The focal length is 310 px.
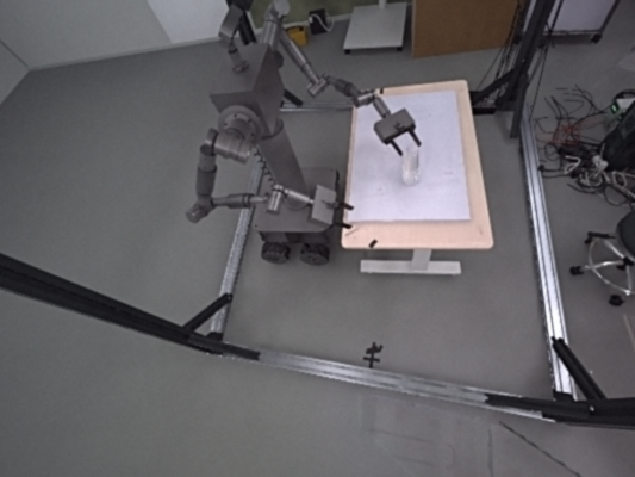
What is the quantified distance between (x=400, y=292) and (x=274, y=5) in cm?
154.5

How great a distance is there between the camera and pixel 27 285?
0.90 meters

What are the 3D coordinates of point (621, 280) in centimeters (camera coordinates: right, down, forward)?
(157.8, 22.0, 160.2)

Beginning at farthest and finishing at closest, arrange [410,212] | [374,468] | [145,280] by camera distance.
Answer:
[145,280]
[374,468]
[410,212]

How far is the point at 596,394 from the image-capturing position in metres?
1.16

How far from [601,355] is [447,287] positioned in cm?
73.3

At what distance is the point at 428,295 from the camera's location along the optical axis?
1.78 metres

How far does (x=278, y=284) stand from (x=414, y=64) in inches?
89.50

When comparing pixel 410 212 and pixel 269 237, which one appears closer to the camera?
pixel 410 212

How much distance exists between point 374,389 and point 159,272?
65.55 inches

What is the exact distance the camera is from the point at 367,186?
1.44 meters

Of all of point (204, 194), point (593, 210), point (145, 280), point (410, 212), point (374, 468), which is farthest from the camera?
point (145, 280)

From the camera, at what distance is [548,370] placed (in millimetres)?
1486

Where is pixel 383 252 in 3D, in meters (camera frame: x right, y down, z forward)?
(0.414, 0.087, 1.962)

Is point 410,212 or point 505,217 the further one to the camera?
point 505,217

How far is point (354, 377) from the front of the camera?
1.62 meters

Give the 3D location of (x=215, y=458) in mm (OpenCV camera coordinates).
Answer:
(-527, 1133, 1610)

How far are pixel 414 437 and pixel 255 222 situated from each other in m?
1.41

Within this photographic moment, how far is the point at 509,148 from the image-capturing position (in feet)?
7.00

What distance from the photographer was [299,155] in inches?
99.24

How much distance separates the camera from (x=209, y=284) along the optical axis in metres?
2.12

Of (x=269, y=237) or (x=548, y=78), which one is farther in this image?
(x=548, y=78)

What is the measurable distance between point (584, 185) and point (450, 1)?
5.541 feet
